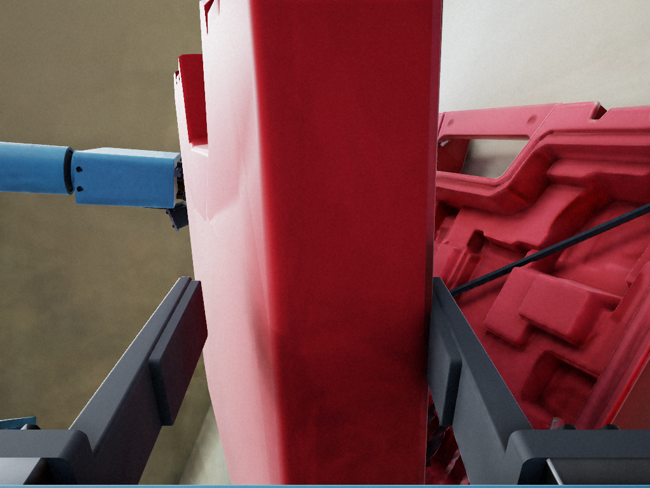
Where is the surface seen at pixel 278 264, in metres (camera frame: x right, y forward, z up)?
(-0.012, 0.115, -0.005)

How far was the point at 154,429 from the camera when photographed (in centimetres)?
11.6

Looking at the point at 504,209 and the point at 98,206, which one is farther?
the point at 98,206

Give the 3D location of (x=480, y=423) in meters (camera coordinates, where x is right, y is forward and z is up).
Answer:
(0.034, 0.099, -0.039)

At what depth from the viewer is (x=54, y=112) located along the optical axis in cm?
57.8

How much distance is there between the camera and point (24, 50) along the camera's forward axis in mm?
563

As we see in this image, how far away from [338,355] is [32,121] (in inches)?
23.90

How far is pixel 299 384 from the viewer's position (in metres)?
0.124

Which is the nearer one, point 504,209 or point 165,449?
point 504,209

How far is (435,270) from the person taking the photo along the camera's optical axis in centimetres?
30.4

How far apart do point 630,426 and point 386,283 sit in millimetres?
126

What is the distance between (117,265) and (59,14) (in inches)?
13.01

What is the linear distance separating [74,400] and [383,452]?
1.931ft

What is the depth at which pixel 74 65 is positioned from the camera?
0.587m

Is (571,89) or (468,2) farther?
(468,2)

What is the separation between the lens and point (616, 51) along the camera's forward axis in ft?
0.923

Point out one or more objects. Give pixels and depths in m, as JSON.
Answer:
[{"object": "long black rod", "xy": [566, 244], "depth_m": 0.238}]

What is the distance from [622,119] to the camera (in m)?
0.211
